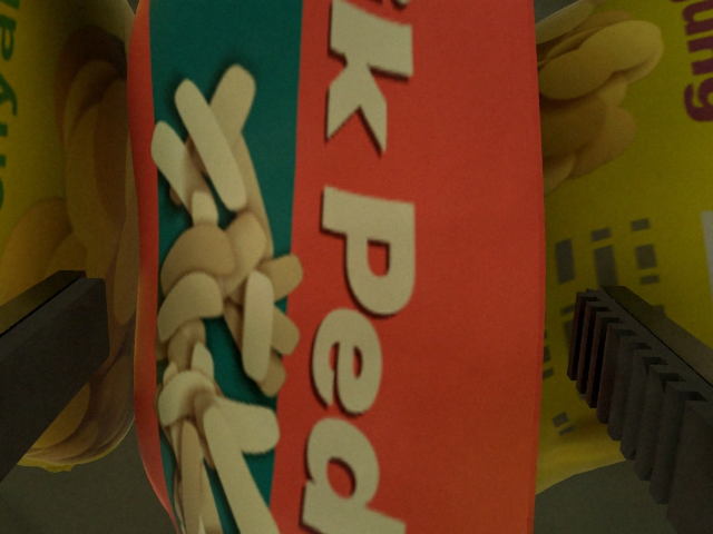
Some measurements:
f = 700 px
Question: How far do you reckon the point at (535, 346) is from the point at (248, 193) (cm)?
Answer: approximately 4.2 centimeters

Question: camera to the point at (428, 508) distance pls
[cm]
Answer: approximately 7.5 centimeters

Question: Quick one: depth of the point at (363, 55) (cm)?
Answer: approximately 8.3 centimeters

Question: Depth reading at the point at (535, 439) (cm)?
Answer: approximately 7.6 centimeters

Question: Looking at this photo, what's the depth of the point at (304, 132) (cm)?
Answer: approximately 9.0 centimeters

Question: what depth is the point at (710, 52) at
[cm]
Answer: approximately 10.7 centimeters

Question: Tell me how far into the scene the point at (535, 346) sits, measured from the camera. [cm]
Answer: approximately 7.5 centimeters

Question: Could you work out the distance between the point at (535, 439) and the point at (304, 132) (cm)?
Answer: approximately 4.7 centimeters

